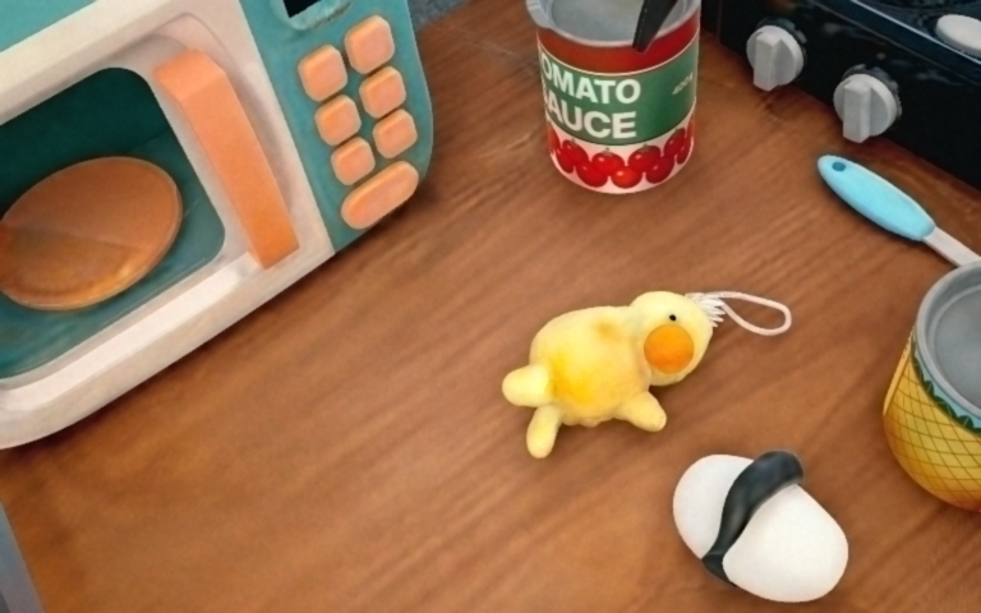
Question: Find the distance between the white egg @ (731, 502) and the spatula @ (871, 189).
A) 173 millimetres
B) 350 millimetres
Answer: A)

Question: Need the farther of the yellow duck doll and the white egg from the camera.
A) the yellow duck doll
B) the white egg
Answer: A)

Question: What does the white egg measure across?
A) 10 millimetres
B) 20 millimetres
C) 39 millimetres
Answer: C)

